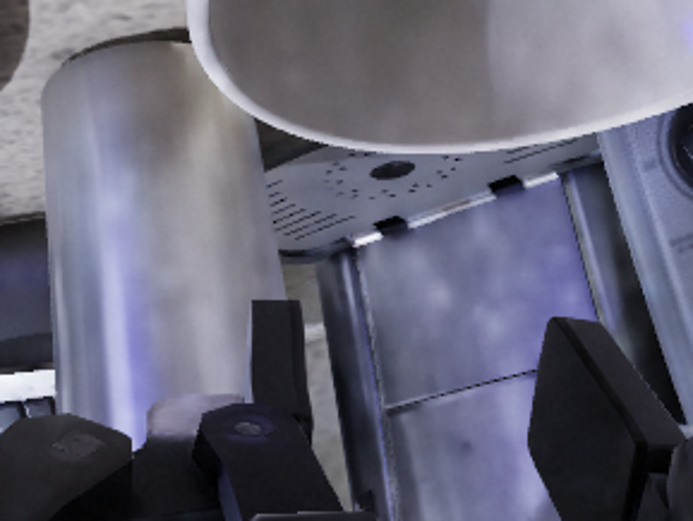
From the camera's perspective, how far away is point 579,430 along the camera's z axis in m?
0.157

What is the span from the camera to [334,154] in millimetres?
440

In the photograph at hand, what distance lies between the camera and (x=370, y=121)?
29.5 cm

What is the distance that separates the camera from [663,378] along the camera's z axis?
0.453 metres

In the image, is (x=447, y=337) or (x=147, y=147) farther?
(x=447, y=337)

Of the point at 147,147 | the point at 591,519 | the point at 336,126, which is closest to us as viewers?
the point at 591,519

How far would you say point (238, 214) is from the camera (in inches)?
14.31

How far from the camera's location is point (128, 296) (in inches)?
13.47

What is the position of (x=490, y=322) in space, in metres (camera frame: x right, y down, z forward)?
(0.058, 0.025, 0.489)

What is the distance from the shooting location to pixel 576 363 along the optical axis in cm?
15.9

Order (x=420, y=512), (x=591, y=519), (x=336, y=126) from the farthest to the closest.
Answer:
(x=420, y=512) > (x=336, y=126) > (x=591, y=519)

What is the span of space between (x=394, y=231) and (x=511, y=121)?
216mm

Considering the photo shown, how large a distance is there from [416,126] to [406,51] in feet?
0.066

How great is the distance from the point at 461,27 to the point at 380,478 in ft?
0.793

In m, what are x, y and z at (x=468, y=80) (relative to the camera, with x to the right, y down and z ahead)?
(0.032, -0.047, 0.308)

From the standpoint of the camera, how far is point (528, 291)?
0.484 metres

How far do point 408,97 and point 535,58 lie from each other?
0.117ft

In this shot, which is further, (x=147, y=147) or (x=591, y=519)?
(x=147, y=147)

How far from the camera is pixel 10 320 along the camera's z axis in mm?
481

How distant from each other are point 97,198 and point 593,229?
0.693ft

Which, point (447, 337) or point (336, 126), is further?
point (447, 337)

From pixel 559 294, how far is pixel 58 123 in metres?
0.213

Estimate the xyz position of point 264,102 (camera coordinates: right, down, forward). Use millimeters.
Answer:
(-19, -36, 267)
